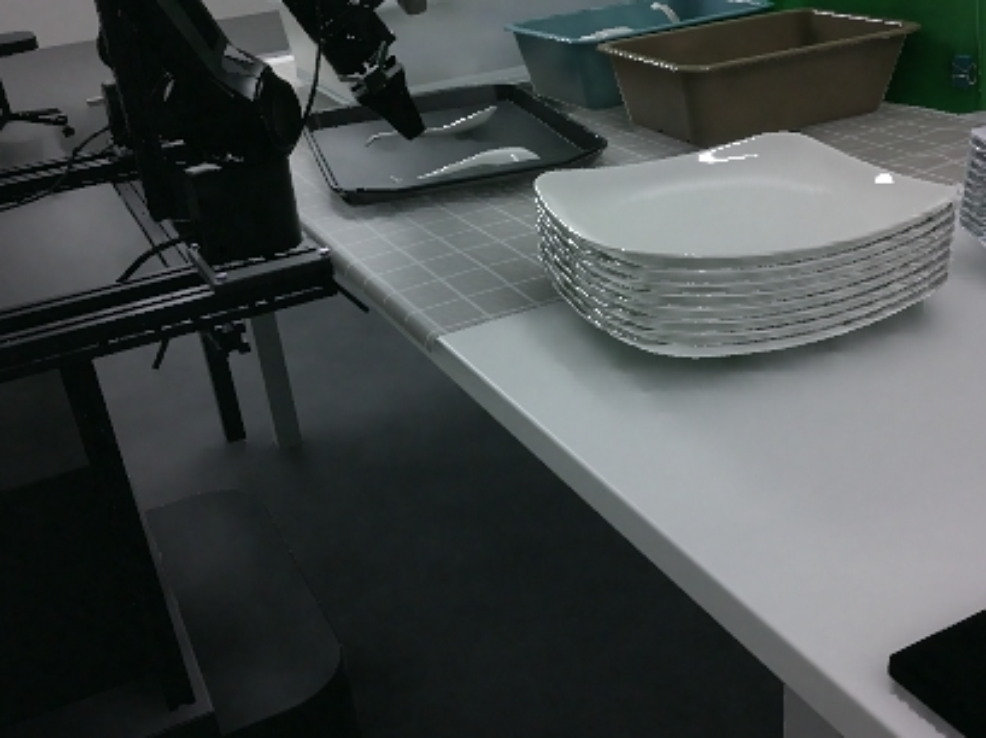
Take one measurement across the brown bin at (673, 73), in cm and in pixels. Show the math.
True size ≈ 29.8 cm
Edges: (624, 100), (901, 51)
Size in the image = √((901 − 624)² + (100 − 51)²) = 281 px
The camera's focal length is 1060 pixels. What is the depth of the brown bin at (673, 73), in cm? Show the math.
Distance = focal length × true size ÷ size in the image = 1060 × 29.8 ÷ 281 = 112.4 cm
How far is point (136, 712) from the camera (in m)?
1.170
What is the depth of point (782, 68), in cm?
109.2
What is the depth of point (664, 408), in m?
0.629
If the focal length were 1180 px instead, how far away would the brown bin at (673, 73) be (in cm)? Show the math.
Distance = focal length × true size ÷ size in the image = 1180 × 29.8 ÷ 281 = 125.1 cm
